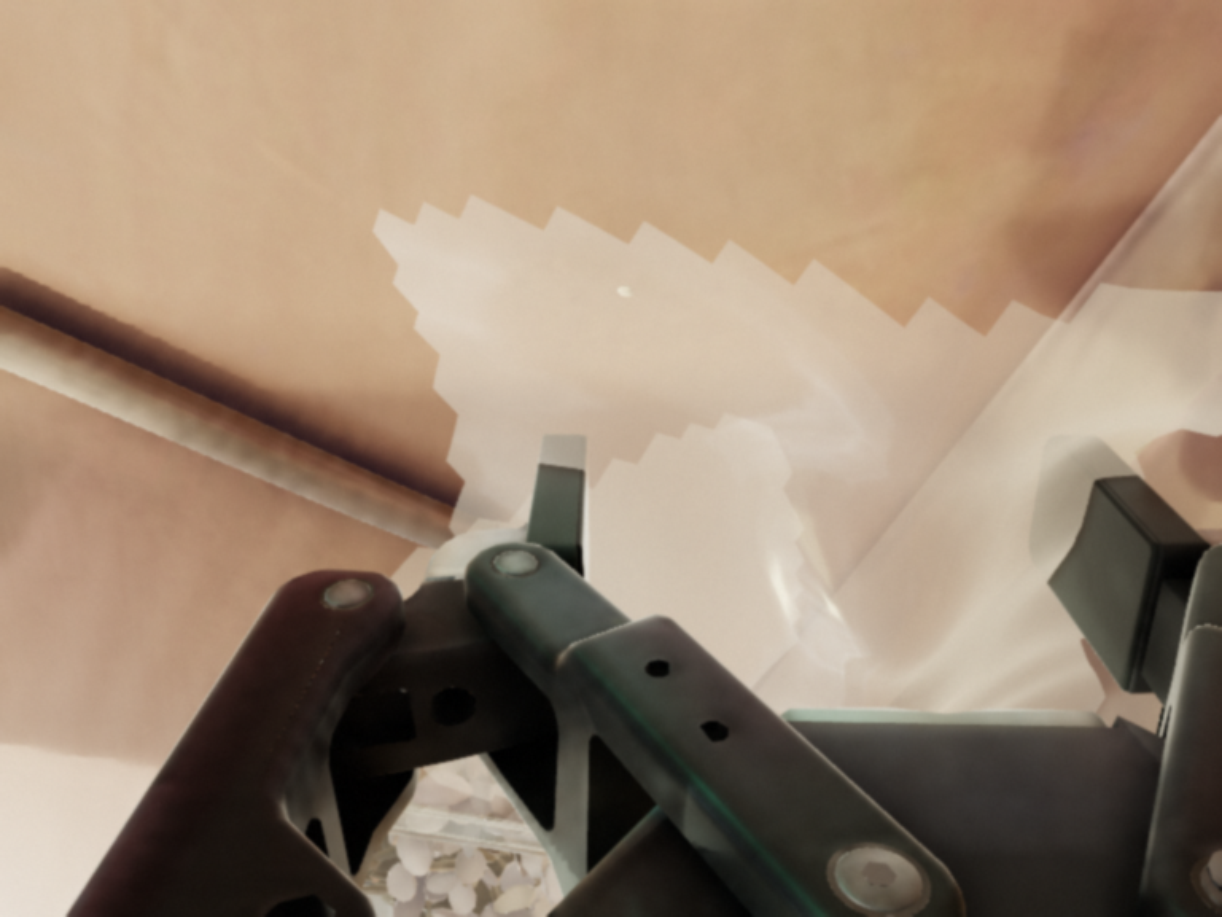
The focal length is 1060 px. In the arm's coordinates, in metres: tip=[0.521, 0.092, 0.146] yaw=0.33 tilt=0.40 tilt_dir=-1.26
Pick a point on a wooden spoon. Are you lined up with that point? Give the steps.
Wooden spoon: at (96, 370)
Spot straight below the gripper: (768, 240)
Offset right in the picture ≈ -0.141 m
Offset up in the picture ≈ -0.027 m
Picture right, in the arm's axes = (cos(yaw), sin(yaw)) = (cos(0.33), sin(0.33)) = (0.946, 0.324)
Picture up, in the arm's axes = (-sin(yaw), cos(yaw)) = (-0.324, 0.946)
Move = offset right · picture right + offset up · picture up = -0.141 · (0.946, 0.324) + (-0.027) · (-0.324, 0.946) = (-0.125, -0.071) m
New position = tip + move = (0.521, 0.092) + (-0.125, -0.071) = (0.396, 0.021) m
Length of the move = √((-0.125)² + (-0.071)²) = 0.144 m
Lined up (within 0.02 m)? 0.144 ≥ 0.02, so no
